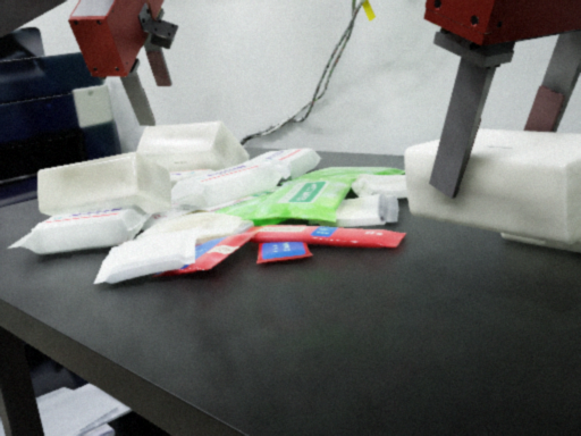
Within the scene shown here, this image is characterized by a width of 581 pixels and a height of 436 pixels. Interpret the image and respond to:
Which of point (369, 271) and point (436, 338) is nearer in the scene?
point (436, 338)

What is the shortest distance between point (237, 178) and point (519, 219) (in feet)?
1.443

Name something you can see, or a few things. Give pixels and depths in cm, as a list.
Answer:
- green wipes pack (317, 200): 70.3 cm
- red toothpaste sachet (323, 236): 62.7 cm
- white rectangular block (100, 178): 74.7 cm
- long white packet (129, 263): 59.9 cm

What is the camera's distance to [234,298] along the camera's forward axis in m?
0.533

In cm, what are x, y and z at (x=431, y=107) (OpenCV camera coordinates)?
(19.1, -14.9, 95.5)

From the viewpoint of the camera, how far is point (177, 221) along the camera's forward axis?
2.397ft

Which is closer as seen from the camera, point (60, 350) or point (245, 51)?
point (60, 350)

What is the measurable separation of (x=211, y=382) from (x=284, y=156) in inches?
22.59

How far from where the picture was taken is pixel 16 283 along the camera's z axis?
0.642m

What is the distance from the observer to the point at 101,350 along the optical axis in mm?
468

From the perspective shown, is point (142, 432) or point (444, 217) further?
point (142, 432)

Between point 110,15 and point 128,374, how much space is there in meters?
0.433

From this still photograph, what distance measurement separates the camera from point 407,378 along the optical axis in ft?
1.241

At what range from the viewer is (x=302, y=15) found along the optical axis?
1.096 metres

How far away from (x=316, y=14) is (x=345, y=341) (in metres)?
0.746

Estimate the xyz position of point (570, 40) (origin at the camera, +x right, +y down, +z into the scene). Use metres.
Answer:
(0.180, -0.114, 0.456)

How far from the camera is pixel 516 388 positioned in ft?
1.161

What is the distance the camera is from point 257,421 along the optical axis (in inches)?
13.98
